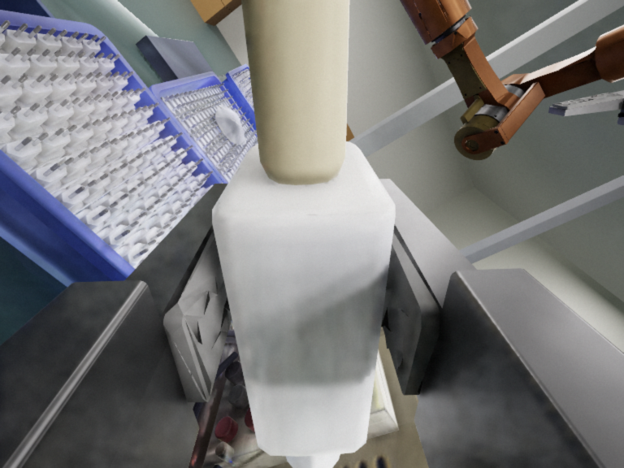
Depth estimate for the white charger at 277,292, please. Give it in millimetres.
Maybe 40 millimetres.
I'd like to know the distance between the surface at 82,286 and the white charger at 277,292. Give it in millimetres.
Somewhere around 21 millimetres.
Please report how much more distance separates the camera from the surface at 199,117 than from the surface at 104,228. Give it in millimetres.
My estimate is 308 millimetres.
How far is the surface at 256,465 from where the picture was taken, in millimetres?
196 millimetres or so.
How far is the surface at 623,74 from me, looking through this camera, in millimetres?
Close to 362 millimetres.
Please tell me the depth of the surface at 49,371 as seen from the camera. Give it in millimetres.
It's 20 millimetres away.
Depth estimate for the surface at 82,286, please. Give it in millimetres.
It's about 28 millimetres away.
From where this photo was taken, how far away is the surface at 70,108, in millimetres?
I'd estimate 338 millimetres.
